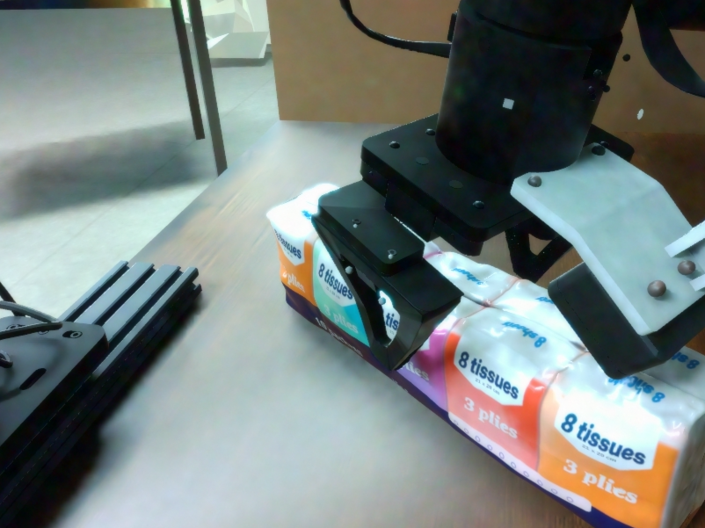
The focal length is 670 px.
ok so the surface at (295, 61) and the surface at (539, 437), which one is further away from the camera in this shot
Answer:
The surface at (295, 61)
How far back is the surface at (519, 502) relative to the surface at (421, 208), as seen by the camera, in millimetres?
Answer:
Approximately 58 mm
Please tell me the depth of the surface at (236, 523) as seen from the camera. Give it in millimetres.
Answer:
Approximately 300 mm
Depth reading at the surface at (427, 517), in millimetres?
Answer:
Approximately 296 mm
